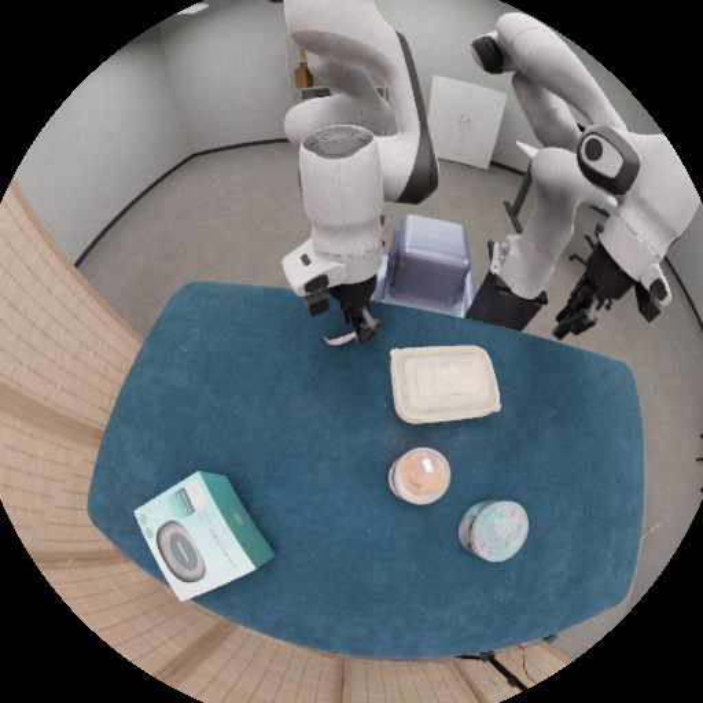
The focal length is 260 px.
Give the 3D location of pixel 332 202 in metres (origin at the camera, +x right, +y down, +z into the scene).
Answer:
(-0.018, -0.141, 0.221)

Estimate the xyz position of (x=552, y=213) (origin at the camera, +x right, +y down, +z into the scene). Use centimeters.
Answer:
(41.3, -28.3, 37.4)

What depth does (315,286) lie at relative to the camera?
1.010 feet

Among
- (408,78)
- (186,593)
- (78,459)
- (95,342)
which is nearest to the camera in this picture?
(408,78)

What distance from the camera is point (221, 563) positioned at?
0.244m

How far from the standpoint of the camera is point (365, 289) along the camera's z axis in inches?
13.68

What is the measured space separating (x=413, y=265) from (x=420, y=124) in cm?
43.9

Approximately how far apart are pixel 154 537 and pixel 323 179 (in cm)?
52.3

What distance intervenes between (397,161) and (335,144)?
0.357 ft

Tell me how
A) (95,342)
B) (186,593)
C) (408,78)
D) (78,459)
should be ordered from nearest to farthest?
(408,78) → (186,593) → (78,459) → (95,342)

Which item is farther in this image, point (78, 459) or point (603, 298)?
point (78, 459)

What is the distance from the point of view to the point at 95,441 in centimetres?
60.1

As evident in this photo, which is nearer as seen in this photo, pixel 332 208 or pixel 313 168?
pixel 313 168

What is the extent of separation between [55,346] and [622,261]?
1.304m

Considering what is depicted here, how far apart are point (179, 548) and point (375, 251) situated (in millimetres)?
493

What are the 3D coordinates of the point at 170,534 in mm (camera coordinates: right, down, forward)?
(-267, 271, 255)

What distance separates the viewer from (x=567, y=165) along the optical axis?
261 millimetres

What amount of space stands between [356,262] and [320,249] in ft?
0.146

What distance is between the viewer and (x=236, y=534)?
277 millimetres

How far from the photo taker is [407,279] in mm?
703

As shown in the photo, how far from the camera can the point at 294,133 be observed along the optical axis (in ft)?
1.113

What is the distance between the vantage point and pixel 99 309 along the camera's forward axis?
2.159 ft
